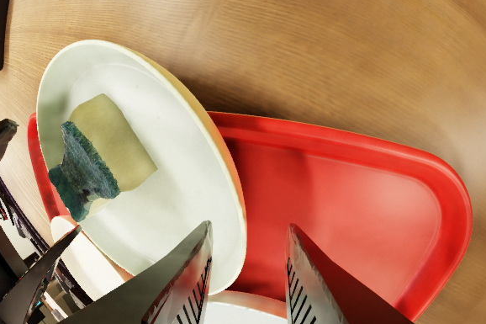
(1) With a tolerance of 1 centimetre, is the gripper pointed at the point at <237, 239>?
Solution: No.
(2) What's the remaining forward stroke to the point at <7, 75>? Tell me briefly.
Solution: 17.9 centimetres more.
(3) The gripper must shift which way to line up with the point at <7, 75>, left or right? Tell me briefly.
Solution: Left.
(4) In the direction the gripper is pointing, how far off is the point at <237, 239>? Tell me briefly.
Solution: Approx. 1.5 centimetres.
